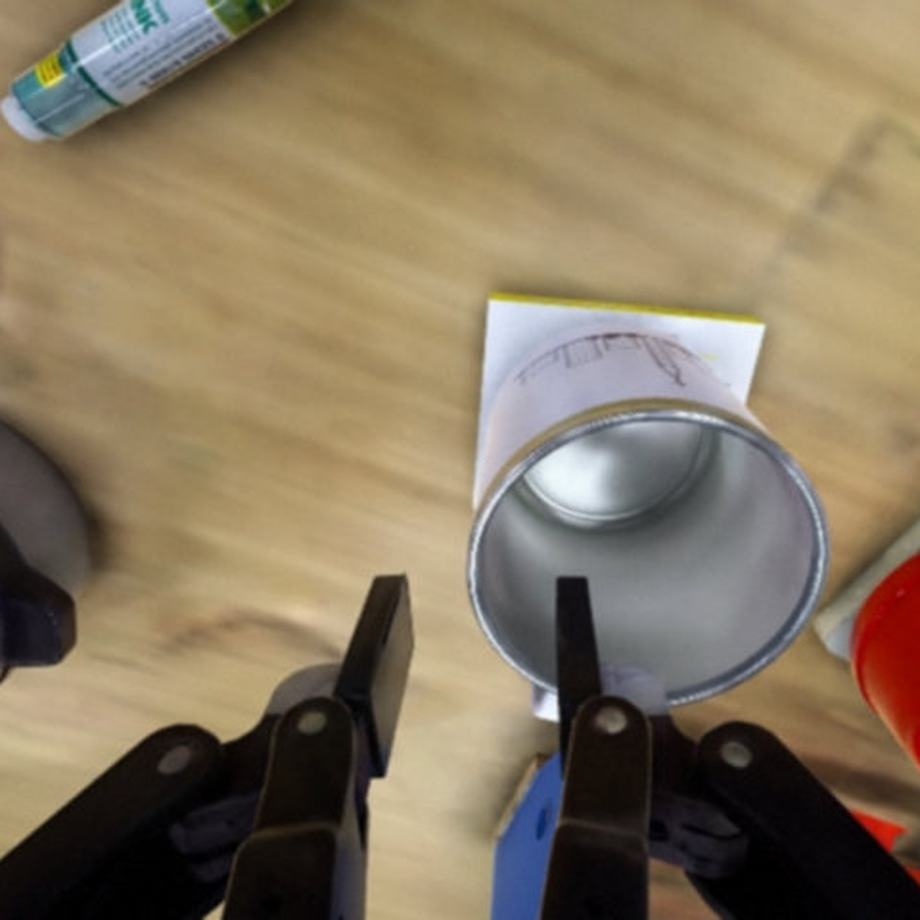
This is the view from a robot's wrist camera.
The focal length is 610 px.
### In 3D, how far are the fingertips from the white drink container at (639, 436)? Roughly is fine. Tell me briefly.
4 inches away.

### Left or right: where is the grey pot at (25, 549) relative to the jaws? Tell me briefly.
Left!

### In image space from the wrist cam, does the gripper go up or down toward pixel (654, 336)? Tell me briefly.
The answer is up.

### In which direction and by how much should the end effector translate sideways to align with pixel (115, 591)? Roughly is fine. Tell me briefly.
Estimate: 7 inches to the left.

### gripper has to go right for pixel (654, 336)?
Yes.

### How far off is the grey pot at (25, 549) from whoever took this picture? Roughly is fine. Tell me briefly.
Maybe 9 inches.

